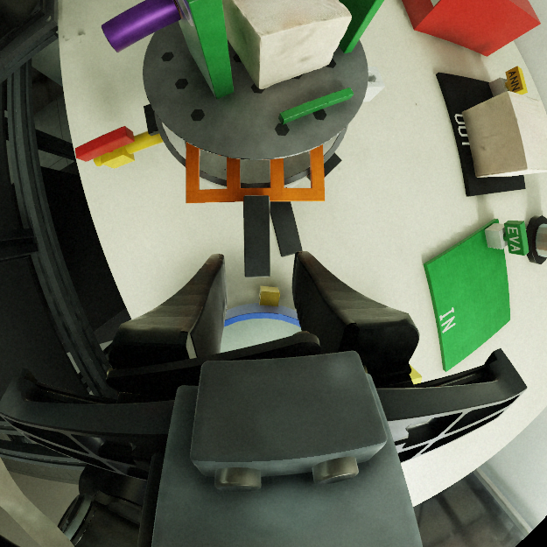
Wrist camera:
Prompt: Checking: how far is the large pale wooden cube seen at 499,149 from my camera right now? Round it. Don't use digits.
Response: nineteen centimetres

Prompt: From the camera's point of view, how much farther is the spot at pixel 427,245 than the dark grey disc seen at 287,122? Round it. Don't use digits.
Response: fifteen centimetres

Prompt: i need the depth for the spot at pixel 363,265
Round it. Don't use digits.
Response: twenty-five centimetres

